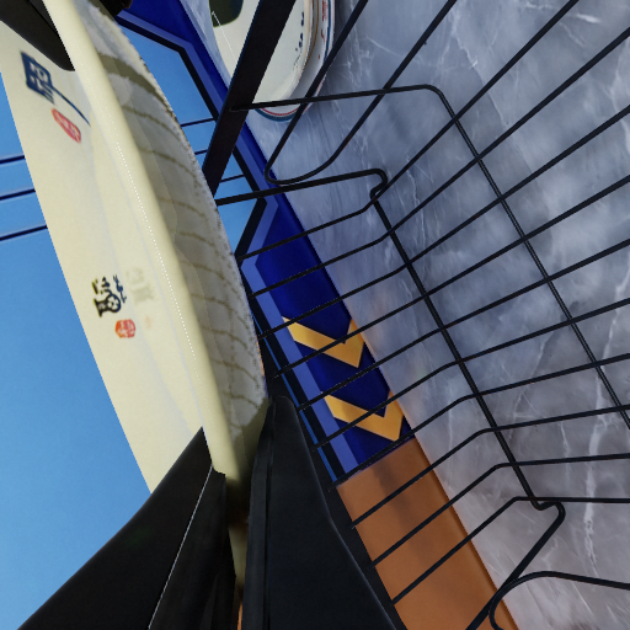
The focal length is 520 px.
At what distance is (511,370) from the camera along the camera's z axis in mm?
366

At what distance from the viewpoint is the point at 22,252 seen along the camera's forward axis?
1.475ft

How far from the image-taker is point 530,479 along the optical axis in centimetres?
38.9

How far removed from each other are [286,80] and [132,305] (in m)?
0.323

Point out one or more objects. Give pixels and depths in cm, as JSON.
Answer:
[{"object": "black dish rack", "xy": [218, 160], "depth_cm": 28.4}]

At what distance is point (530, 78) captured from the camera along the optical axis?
0.279 metres

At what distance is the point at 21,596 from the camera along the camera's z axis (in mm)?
371

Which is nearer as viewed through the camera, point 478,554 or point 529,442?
point 529,442

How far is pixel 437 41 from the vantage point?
31.9 cm

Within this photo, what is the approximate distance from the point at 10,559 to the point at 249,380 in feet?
1.322

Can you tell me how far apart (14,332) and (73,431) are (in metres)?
0.094

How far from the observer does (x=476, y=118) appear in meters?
0.315

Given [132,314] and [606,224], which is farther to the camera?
[606,224]

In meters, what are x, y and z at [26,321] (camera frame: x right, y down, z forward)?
(-0.238, 0.006, 0.432)

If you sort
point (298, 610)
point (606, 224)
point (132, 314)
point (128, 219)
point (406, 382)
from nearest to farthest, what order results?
1. point (298, 610)
2. point (128, 219)
3. point (132, 314)
4. point (606, 224)
5. point (406, 382)

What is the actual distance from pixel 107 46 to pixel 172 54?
23.02 inches

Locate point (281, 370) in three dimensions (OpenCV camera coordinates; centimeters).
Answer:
(-2.2, 3.6, 33.5)

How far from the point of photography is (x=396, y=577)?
47.3cm
